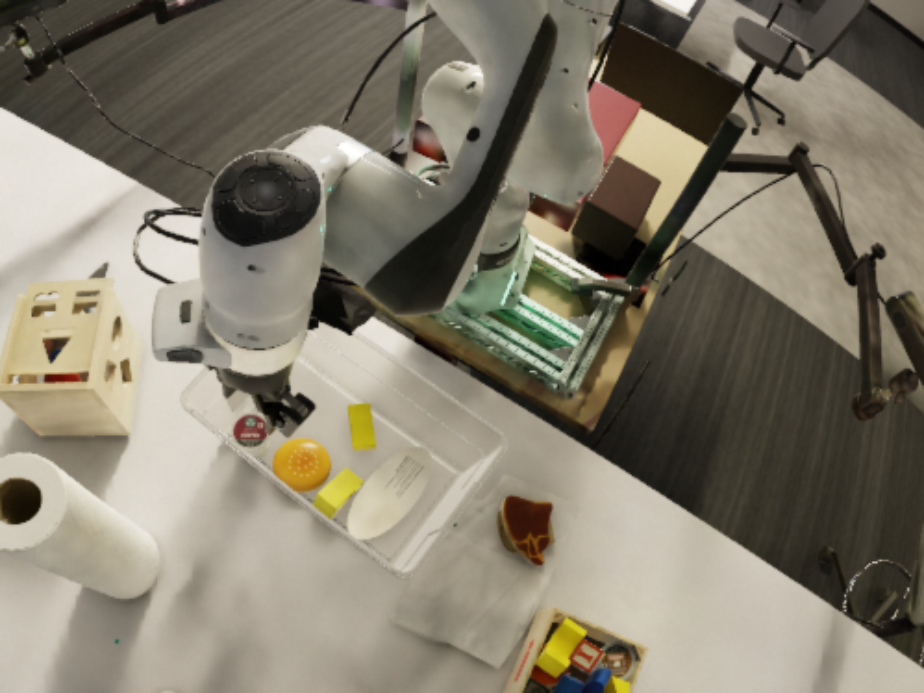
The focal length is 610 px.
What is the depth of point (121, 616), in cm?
65.2
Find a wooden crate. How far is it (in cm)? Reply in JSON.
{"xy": [521, 669], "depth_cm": 63.2}
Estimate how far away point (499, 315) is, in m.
1.030
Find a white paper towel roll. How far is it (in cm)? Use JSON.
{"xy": [26, 493], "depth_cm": 47.1}
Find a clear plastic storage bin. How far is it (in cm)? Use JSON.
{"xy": [443, 430], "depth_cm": 73.0}
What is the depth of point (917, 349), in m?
0.470
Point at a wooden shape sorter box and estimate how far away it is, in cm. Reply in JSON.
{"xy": [26, 332], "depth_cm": 66.2}
